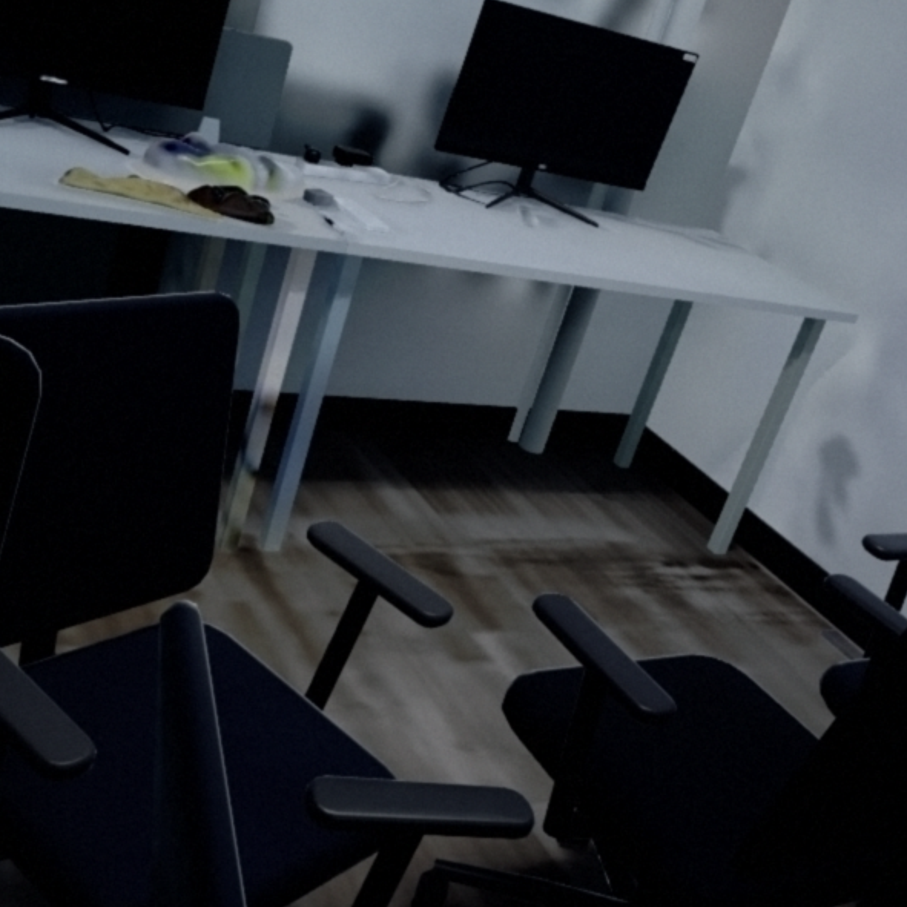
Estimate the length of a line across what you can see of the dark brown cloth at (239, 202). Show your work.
True size ≈ 15.6 cm
Edge pixels: (192, 189), (271, 212)
Apparent size = √((271 - 192)² + (212 - 189)²) = 82 px
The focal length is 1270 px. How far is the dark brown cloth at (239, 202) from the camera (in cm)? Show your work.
Distance from the camera = focal length × true size / apparent size = 1270 × 15.6 / 82 = 241.6 cm
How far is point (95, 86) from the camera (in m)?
2.576
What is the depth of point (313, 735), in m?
1.682
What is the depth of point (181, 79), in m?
2.640
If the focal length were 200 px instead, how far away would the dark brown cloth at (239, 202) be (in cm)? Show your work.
Distance from the camera = focal length × true size / apparent size = 200 × 15.6 / 82 = 38.0 cm
